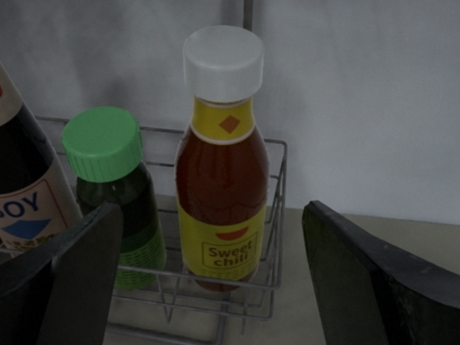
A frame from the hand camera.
Query: Give me the side offset to the dark sauce bottle at 35,198, measured from the fingertips.
A: left: 0.093 meters
B: right: 0.093 meters
Result: A
Query: Which is nearer the gripper, the spot at pixel 131,298 or the spot at pixel 267,188?
A: the spot at pixel 131,298
B: the spot at pixel 267,188
Result: B
Query: Say the depth of the dark sauce bottle at 35,198.
A: 0.118 meters
B: 0.223 meters
Result: B
